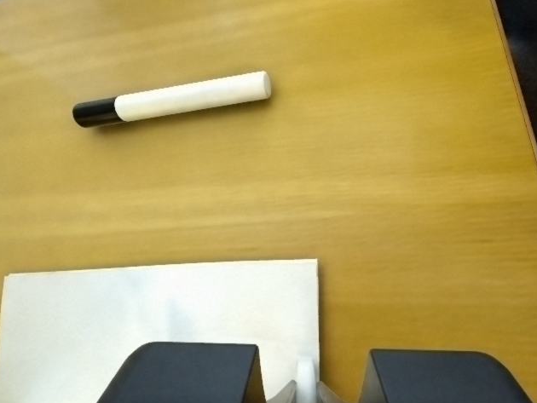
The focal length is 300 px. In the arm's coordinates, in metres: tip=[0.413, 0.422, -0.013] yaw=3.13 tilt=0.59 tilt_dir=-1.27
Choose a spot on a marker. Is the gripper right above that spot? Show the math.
Marker: pixel (125, 111)
Spot straight below the gripper: (310, 379)
Gap right in the picture ≈ -0.124 m
Gap up in the picture ≈ 0.154 m
Picture right, in the arm's axes = (cos(yaw), sin(yaw)) = (cos(3.13), sin(3.13)) = (-1.000, 0.012)
Picture up, in the arm's axes = (-sin(yaw), cos(yaw)) = (-0.012, -1.000)
Move = gap right × picture right + gap up × picture up = -0.124 × (-1.000, 0.012) + 0.154 × (-0.012, -1.000) = (0.122, -0.155) m
New position = tip + move = (0.413, 0.422) + (0.122, -0.155) = (0.535, 0.267) m
Length of the move = √(0.122² + (-0.155)²) = 0.197 m
Lined up (within 0.02 m)? 0.197 ≥ 0.02, so no
